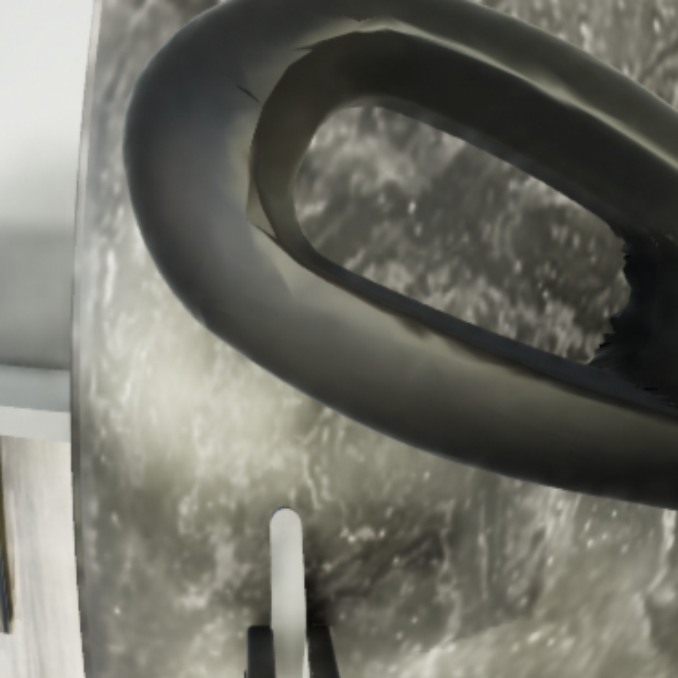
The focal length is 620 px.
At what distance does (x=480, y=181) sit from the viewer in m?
0.16

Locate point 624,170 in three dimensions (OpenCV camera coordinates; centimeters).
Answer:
(1.8, -1.0, 3.5)

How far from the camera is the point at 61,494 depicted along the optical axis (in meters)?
1.01

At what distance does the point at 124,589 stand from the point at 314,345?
0.15 m

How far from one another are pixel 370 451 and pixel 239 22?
136 millimetres

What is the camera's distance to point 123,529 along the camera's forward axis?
153 millimetres

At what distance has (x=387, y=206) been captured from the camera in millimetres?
153

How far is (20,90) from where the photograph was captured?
11.73 inches

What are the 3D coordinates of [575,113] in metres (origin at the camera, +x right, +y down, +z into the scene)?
(0.014, -0.012, 0.032)

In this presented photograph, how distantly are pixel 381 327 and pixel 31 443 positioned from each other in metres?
1.11

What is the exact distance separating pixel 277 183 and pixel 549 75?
1.7 cm

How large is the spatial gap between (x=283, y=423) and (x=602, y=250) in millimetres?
98

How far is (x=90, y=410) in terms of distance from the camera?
0.15m

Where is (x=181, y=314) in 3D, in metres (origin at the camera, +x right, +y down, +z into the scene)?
(-0.039, -0.006, 0.150)

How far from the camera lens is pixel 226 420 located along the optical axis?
0.15 meters

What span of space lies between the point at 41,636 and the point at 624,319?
1.29 m

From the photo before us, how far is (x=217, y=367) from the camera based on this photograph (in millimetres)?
152

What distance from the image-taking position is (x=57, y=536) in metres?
1.01
